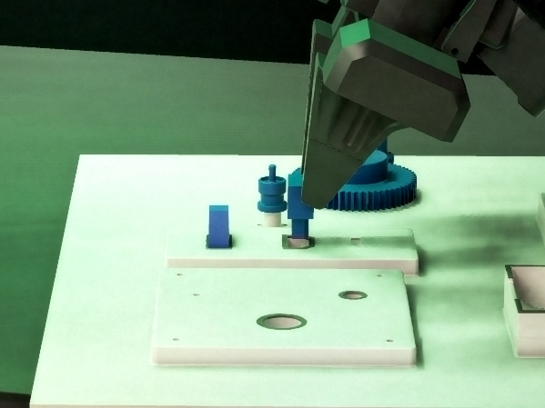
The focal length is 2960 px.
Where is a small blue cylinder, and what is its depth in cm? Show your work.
Position in the image: (270, 194)
Opposite edges: (272, 164), (272, 212)
Apparent size = 212 - 164 = 48 px
True size ≈ 2.3 cm
Depth = focal length · true size / apparent size = 2960 · 2.3 / 48 = 141.8 cm
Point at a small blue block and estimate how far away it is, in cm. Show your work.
Position in the image: (217, 215)
Opposite edges: (218, 205), (218, 247)
Apparent size = 247 - 205 = 42 px
True size ≈ 2.1 cm
Depth = focal length · true size / apparent size = 2960 · 2.1 / 42 = 148.0 cm
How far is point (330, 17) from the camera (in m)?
2.154
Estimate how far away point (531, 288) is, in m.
1.315
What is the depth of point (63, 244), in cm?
141.9
